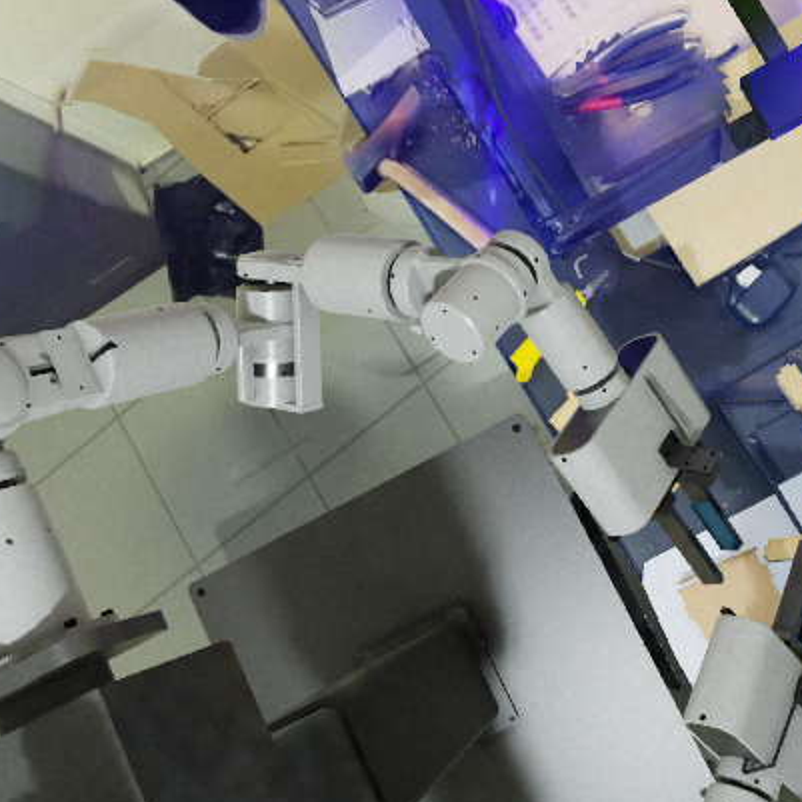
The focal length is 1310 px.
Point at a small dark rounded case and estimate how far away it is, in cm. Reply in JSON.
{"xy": [765, 295], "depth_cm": 129.9}
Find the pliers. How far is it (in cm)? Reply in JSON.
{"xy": [585, 85], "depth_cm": 135.6}
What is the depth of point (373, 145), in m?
1.435
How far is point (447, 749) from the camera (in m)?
1.489
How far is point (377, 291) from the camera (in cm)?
108.8
